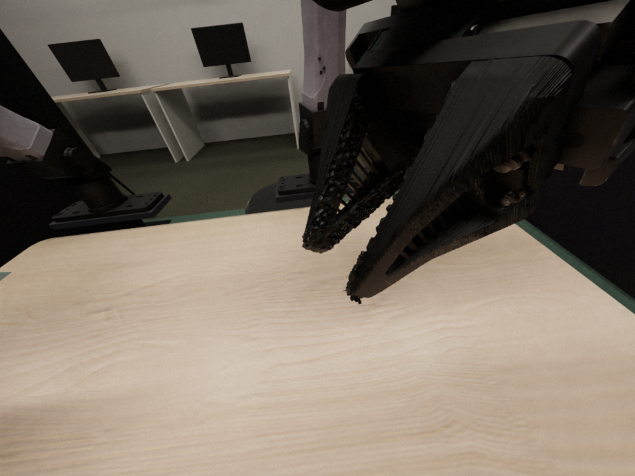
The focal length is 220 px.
Give me the range from the camera to the surface at column 14, row 440.
Answer:
Approximately 7.0 inches.
Given 6.9 inches, is the surface at column 310, row 276 nearer the camera than that? Yes or no?
Answer:
No
Which one is closer to the lens, the surface at column 632, row 264 or the surface at column 59, row 436, in this image?
Answer:
It looks like the surface at column 59, row 436 is nearer.
From the camera, how far is the surface at column 227, row 215?
Answer:
Roughly 65.5 inches.
Range to the surface at column 555, row 279?
Answer:
About 9.5 inches.
